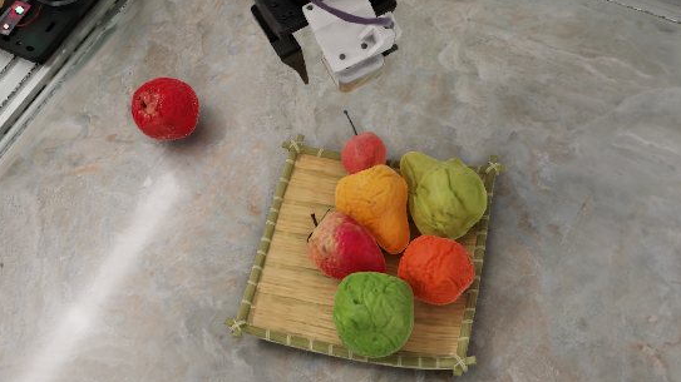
Judging by eye, the orange fruit seen at <366, 191> is 84.5 cm from the camera.
The spot at <95, 261> sits 90.6 cm from the camera.
The distance of the red-orange fruit seen at <420, 267> from the orange fruit seen at <366, 191> is about 9.0 cm.
Looking through the camera, the green fruit seen at <369, 311> is about 77.1 cm away.
The range from the camera to the red-orange fruit seen at <420, 267> is 80.4 cm.
The yellow-green pear seen at <444, 194> appears at a camera distance of 83.1 cm.
From the viewpoint of this photo, the dark red fruit seen at <167, 102> is 92.0 cm away.
Measured point to point, the yellow-green pear seen at <444, 194> and the small pinkish-red fruit seen at <355, 152> are 10.4 cm apart.
